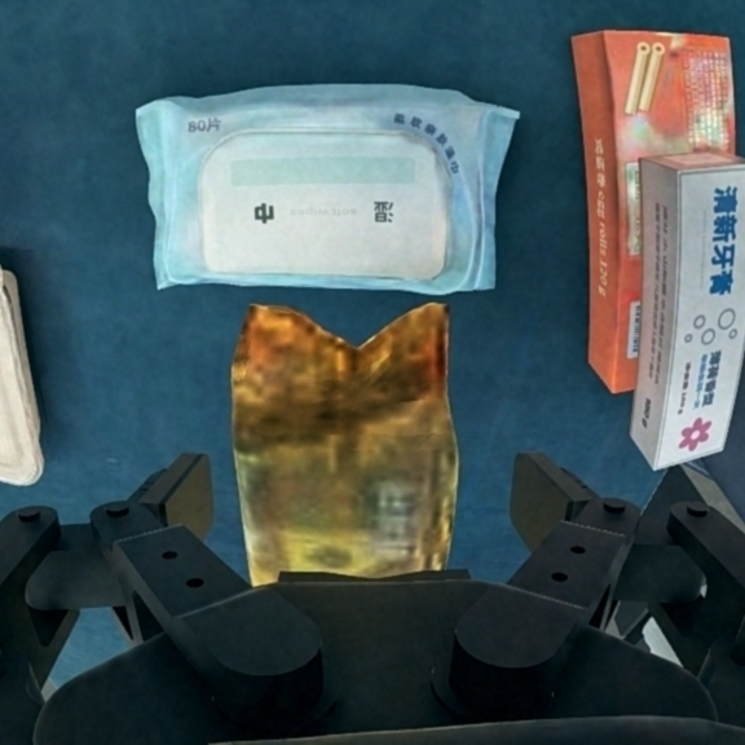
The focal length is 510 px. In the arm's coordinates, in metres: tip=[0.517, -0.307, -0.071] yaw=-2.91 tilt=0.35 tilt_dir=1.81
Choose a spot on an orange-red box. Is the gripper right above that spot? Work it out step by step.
Orange-red box: at (661, 93)
Spot straight below the gripper: (360, 436)
Gap right in the image ≈ 0.166 m
Gap up in the image ≈ 0.123 m
Image right, in the arm's axes = (cos(yaw), sin(yaw)) = (cos(-2.91), sin(-2.91)) = (-0.973, -0.230)
Image up, in the arm's axes = (-sin(yaw), cos(yaw)) = (0.230, -0.973)
Move = gap right × image right + gap up × image up = 0.166 × (-0.973, -0.230) + 0.123 × (0.230, -0.973) = (-0.133, -0.158) m
Target = tip + move = (0.517, -0.307) + (-0.133, -0.158) = (0.384, -0.465) m
Length of the move = √((-0.133)² + (-0.158)²) = 0.207 m
Lined up (within 0.02 m)? 0.207 ≥ 0.02, so no
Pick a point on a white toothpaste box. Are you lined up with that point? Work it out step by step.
White toothpaste box: at (678, 409)
Spot straight below the gripper: (360, 436)
Gap right in the image ≈ 0.198 m
Gap up in the image ≈ -0.054 m (measured in the arm's xy plane; from this camera angle, the point appears above the landing spot)
Image right, in the arm's axes = (cos(yaw), sin(yaw)) = (cos(-2.91), sin(-2.91)) = (-0.973, -0.230)
Image up, in the arm's axes = (-sin(yaw), cos(yaw)) = (0.230, -0.973)
Move = gap right × image right + gap up × image up = 0.198 × (-0.973, -0.230) + (-0.054) × (0.230, -0.973) = (-0.205, 0.007) m
Target = tip + move = (0.517, -0.307) + (-0.205, 0.007) = (0.312, -0.300) m
Length of the move = √((-0.205)² + 0.007²) = 0.205 m
Lined up (within 0.02 m)? 0.205 ≥ 0.02, so no
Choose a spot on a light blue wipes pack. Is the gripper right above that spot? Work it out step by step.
Light blue wipes pack: at (393, 179)
Spot straight below the gripper: (360, 436)
Gap right in the image ≈ 0.016 m
Gap up in the image ≈ 0.065 m
Image right, in the arm's axes = (cos(yaw), sin(yaw)) = (cos(-2.91), sin(-2.91)) = (-0.973, -0.230)
Image up, in the arm's axes = (-sin(yaw), cos(yaw)) = (0.230, -0.973)
Move = gap right × image right + gap up × image up = 0.016 × (-0.973, -0.230) + 0.065 × (0.230, -0.973) = (-0.001, -0.067) m
Target = tip + move = (0.517, -0.307) + (-0.001, -0.067) = (0.516, -0.374) m
Length of the move = √((-0.001)² + (-0.067)²) = 0.067 m
Lined up (within 0.02 m)? 0.067 ≥ 0.02, so no
